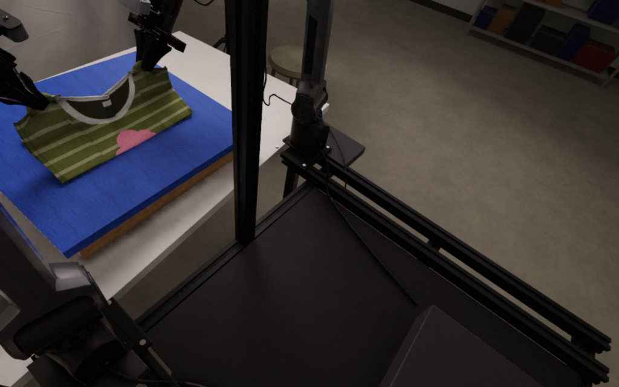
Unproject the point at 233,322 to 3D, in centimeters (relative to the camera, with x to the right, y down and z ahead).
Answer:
(-13.8, 23.5, 56.8)

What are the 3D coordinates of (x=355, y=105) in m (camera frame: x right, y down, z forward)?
(0.363, -0.690, 2.448)

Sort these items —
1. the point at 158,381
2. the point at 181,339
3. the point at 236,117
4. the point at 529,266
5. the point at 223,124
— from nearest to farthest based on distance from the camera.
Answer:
the point at 236,117 < the point at 158,381 < the point at 181,339 < the point at 223,124 < the point at 529,266

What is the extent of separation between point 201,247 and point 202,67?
0.799 meters

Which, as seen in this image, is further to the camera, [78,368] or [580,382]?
[580,382]

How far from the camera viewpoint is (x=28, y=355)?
1.194 ft

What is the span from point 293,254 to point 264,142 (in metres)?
0.357

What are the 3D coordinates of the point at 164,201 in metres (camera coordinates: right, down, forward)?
(-0.317, 0.018, 0.684)

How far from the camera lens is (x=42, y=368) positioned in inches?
17.34

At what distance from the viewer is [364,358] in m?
0.566

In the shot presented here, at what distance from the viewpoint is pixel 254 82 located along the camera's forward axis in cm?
39.7

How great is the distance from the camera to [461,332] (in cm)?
55.4

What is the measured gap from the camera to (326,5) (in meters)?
0.573

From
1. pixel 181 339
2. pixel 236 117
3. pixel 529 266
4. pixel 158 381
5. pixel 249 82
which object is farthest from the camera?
pixel 529 266

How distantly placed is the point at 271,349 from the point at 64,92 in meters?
0.775

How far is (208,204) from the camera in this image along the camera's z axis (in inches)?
28.14

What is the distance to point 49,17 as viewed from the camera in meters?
1.179

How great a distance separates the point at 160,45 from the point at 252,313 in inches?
23.32

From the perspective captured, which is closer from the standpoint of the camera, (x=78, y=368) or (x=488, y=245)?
(x=78, y=368)

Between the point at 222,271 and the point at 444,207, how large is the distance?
160.6cm

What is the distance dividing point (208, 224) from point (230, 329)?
1.052m

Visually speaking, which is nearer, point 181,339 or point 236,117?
point 236,117

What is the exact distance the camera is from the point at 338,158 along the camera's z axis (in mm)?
859
